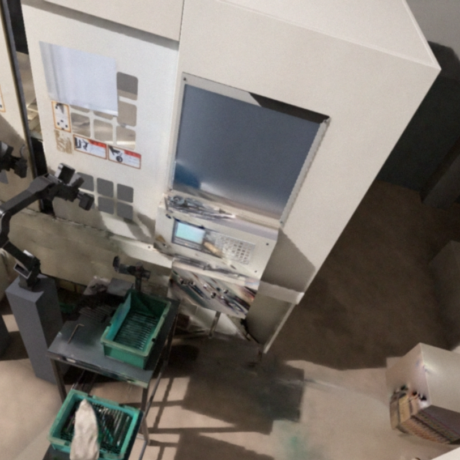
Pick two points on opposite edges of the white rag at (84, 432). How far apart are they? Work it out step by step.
Real span ≈ 10.8 cm
Edge pixels: (73, 431), (101, 434)
Span in the image = √((101 − 73)² + (434 − 431)²) = 28 px
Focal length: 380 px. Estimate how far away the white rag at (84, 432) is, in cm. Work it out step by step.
Depth = focal length × real span / span in the image = 380 × 10.8 / 28 = 146.6 cm
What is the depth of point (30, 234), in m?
2.181
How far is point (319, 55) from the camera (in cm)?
117.5
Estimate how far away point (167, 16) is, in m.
1.176
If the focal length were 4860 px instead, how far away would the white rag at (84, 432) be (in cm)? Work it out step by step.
Depth = focal length × real span / span in the image = 4860 × 10.8 / 28 = 1874.6 cm
